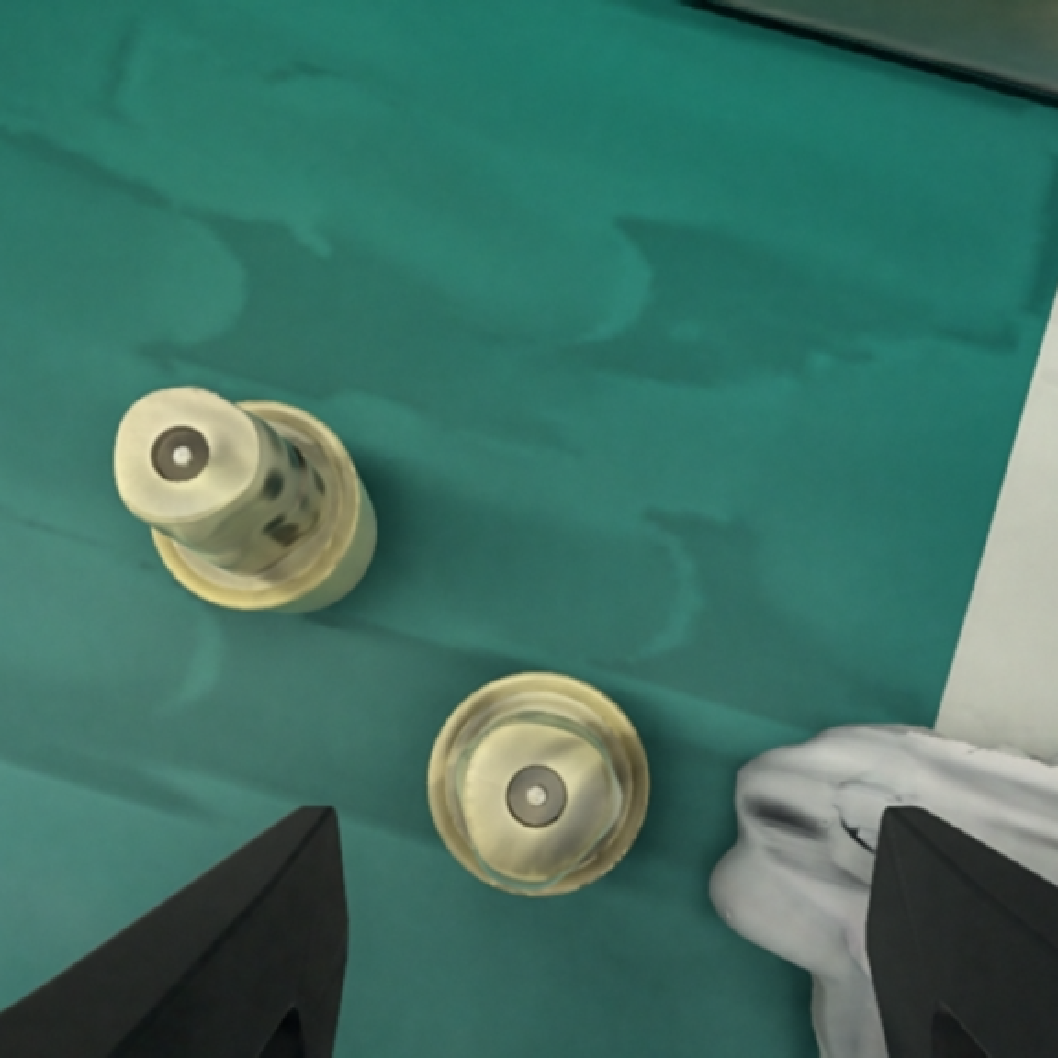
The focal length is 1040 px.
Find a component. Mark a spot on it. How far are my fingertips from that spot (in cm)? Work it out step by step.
Where the fingertips would meet: pixel (608, 871), depth: about 8.4 cm
Component: pixel (528, 820), depth: about 8.5 cm
Ahead = object depth - fingertip depth = 8.5 - 8.4 = 0.1 cm
Right of the fingertips: about -0.7 cm
Down from the fingertips: about -0.4 cm
Total distance = sqrt(ahead^2 + right^2 + down^2) = sqrt(0.1^2 + (-0.7)^2 + (-0.4)^2) = 0.8 cm
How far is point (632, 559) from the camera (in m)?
0.129
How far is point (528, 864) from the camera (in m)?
0.083
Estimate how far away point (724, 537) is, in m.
0.130
